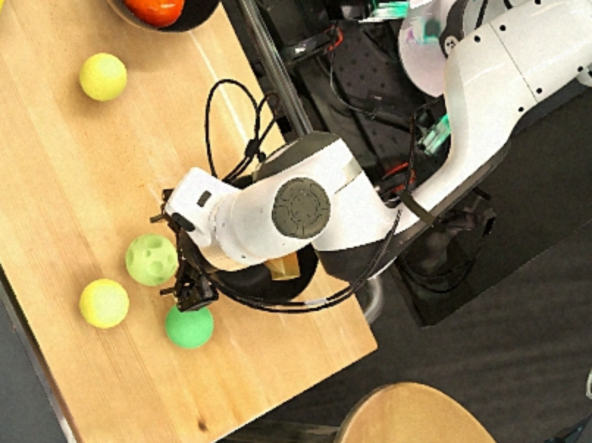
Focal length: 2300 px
Q1. Can you tell how far the light green ball near x=143, y=260 is from the camera?
A1. about 2.83 m

Q2. Can you tell how far the yellow ball near x=97, y=302 is from the camera?
A2. about 2.79 m

Q3. Can you tell how far the surface at x=406, y=204 is from the camera?
A3. about 2.65 m

Q4. Can you tell how far the surface at x=441, y=2 is from the camera?
A4. about 3.23 m

